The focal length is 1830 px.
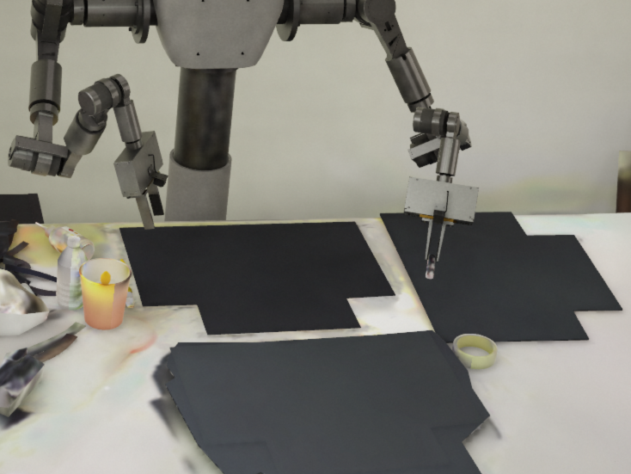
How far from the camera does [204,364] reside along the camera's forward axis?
3941 millimetres

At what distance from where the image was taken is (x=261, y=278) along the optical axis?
4.324m

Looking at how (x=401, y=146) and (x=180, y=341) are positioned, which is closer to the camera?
(x=180, y=341)

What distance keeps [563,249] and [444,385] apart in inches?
30.45

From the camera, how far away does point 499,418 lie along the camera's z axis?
392.5cm

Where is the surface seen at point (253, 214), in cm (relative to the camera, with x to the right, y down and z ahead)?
(-20.4, -7.3, 597.8)

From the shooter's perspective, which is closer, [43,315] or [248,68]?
[43,315]

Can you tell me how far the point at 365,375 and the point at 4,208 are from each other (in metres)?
1.497

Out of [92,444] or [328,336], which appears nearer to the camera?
[92,444]

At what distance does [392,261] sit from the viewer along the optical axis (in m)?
4.468

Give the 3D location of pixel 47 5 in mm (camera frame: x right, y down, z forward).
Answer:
(-621, -536, 4235)

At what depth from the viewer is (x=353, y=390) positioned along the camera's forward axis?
3.916 metres

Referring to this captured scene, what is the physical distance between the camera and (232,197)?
5.928 meters

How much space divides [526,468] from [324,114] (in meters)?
2.286

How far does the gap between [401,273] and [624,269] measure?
1.904ft

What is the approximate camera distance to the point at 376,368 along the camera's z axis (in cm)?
399.9

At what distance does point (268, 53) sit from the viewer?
5697mm
